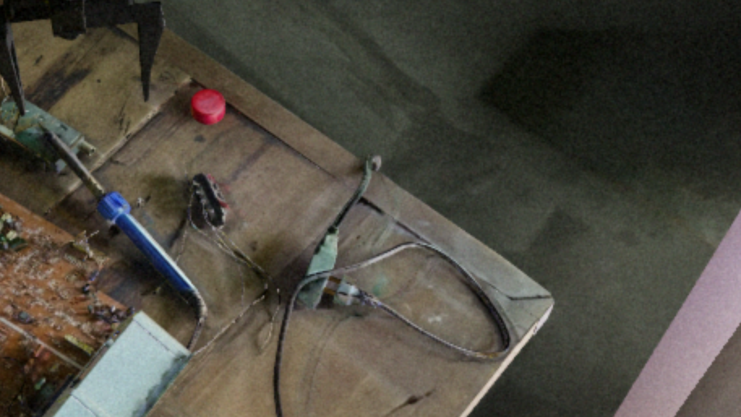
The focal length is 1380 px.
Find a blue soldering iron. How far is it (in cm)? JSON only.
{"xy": [107, 206], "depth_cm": 117.9}
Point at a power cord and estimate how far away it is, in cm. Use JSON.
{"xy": [448, 258], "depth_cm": 117.3}
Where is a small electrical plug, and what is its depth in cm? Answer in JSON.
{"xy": [346, 294], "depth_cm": 114.4}
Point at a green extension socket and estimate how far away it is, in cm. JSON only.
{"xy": [321, 255], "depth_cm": 115.5}
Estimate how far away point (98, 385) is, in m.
1.02
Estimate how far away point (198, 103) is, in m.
1.25
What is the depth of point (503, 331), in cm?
114.8
